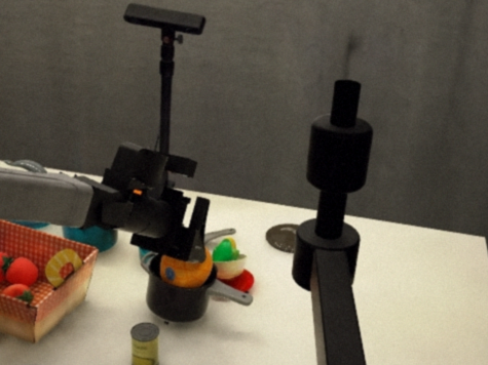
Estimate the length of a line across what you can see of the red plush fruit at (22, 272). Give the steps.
Real size: about 5.4 cm
Opposite edges: (8, 264), (35, 280)
Apparent size = sqrt((35 - 8)^2 + (280 - 264)^2) = 31 px
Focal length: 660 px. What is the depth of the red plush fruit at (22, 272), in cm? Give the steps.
Depth = focal length * real size / apparent size = 660 * 5.4 / 31 = 115.0 cm
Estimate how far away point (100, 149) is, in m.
2.06
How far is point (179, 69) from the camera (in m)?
1.93
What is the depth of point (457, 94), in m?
1.89
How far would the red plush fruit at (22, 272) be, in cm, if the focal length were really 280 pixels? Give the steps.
Depth = focal length * real size / apparent size = 280 * 5.4 / 31 = 48.8 cm
